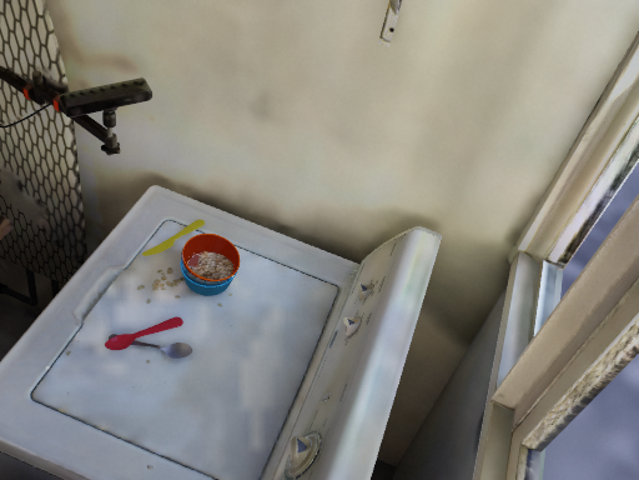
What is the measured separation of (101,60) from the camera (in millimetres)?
1442

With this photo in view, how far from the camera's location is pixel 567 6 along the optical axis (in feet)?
3.434

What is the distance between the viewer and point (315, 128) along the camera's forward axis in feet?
4.494

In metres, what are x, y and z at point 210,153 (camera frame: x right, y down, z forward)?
(-0.258, -0.205, 1.517)

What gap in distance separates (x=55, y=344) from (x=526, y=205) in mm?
971

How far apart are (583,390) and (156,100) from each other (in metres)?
1.075

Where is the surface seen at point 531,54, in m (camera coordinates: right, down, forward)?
(0.367, -0.322, 1.116)

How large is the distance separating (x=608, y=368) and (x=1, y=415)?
974mm

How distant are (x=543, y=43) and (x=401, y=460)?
1.468m

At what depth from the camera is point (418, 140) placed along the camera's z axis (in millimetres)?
1305

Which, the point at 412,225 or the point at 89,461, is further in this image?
the point at 412,225

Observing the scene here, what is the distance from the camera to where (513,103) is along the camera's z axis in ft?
3.889

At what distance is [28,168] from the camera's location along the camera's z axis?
1.633 metres

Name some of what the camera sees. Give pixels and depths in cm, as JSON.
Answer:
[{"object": "orange bowl", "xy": [234, 256], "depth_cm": 137.4}, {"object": "yellow plastic knife", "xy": [181, 233], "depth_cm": 146.2}, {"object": "washer lid", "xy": [224, 393], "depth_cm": 121.3}, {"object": "silver metal spoon", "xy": [182, 348], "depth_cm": 124.6}, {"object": "red plastic spoon", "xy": [167, 324], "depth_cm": 127.8}, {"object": "large washer dial", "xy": [307, 448], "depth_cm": 104.6}]

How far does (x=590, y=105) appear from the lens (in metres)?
1.141

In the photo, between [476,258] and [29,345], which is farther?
[476,258]

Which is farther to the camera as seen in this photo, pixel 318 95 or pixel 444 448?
pixel 444 448

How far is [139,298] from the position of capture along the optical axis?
4.342ft
